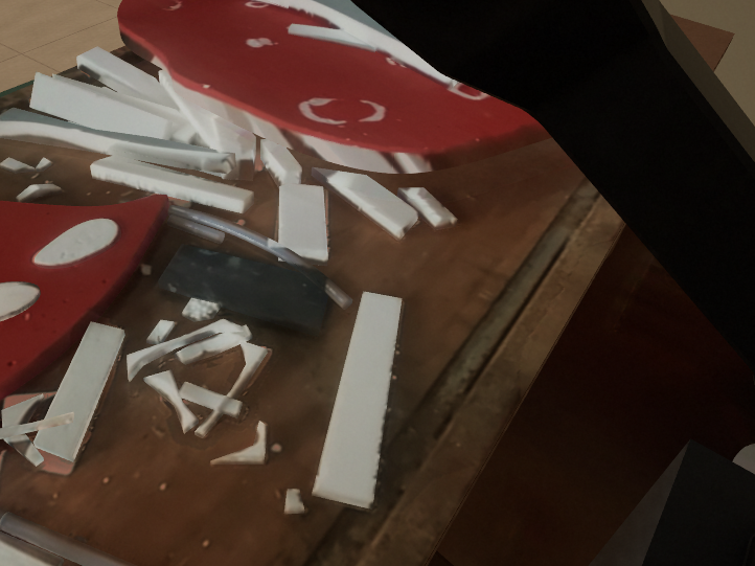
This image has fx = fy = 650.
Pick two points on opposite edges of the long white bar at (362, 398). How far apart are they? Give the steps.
Physical size: about 2.9 cm
Edge pixels: (337, 392), (386, 404)
Size in the image = sqrt((386 - 337)^2 + (404 - 392)^2) = 50 px
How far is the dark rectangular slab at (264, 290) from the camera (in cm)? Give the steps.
Physical size: about 11.3 cm
Edge pixels: (170, 261), (325, 309)
Size in the image = sqrt((325 - 170)^2 + (309 - 261)^2) = 162 px
Distance = focal length * physical size / size in the image = 650 * 11.3 / 162 = 45.3 cm
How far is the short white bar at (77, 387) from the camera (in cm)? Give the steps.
Physical size: about 2.5 cm
Edge pixels: (61, 381), (100, 397)
Size in the image = sqrt((100 - 61)^2 + (397 - 381)^2) = 42 px
Distance = focal length * physical size / size in the image = 650 * 2.5 / 42 = 38.7 cm
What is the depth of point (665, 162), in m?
0.174
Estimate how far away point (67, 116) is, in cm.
58.0
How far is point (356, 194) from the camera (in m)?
0.516
